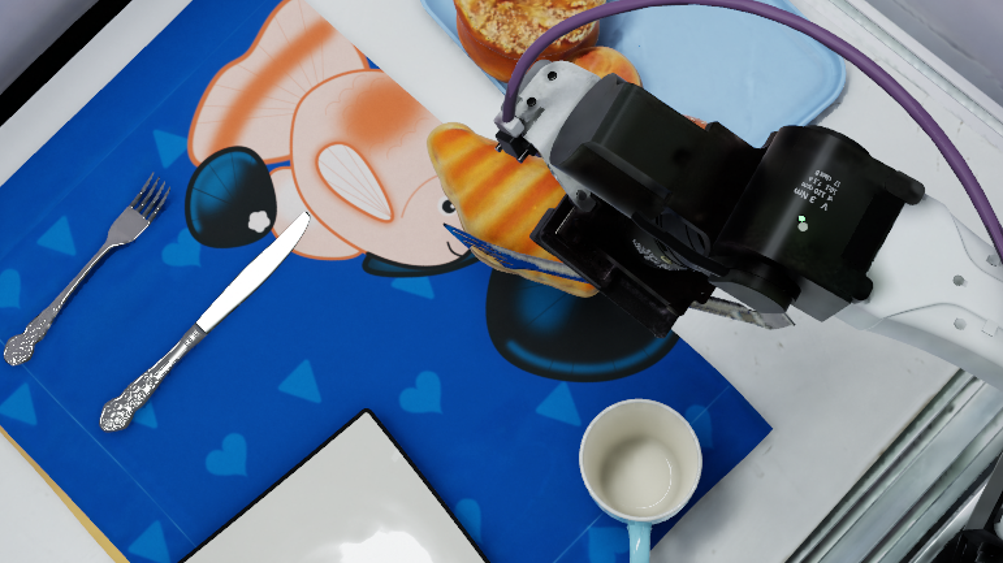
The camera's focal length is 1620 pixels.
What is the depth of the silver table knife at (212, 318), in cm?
127.7
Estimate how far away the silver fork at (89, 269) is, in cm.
129.6
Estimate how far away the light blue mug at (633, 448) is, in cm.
109.3
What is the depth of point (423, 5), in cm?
134.6
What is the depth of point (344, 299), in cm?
128.9
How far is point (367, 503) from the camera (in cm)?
122.4
